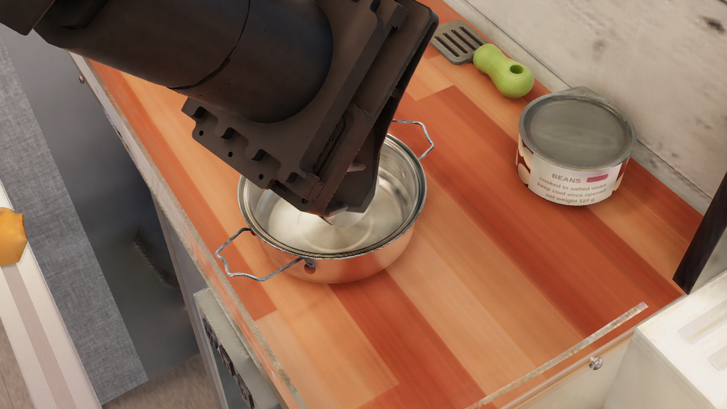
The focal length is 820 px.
The can at pixel x=529, y=164 has a depth from the camera of 0.45 m.
Between the surface at x=493, y=160 and the surface at x=418, y=338, the one more in the foreground is the surface at x=418, y=338.
The range from the camera to the spatula at pixel x=510, y=78 is 0.50 m.
The surface at x=248, y=166 is at a depth of 0.35 m.
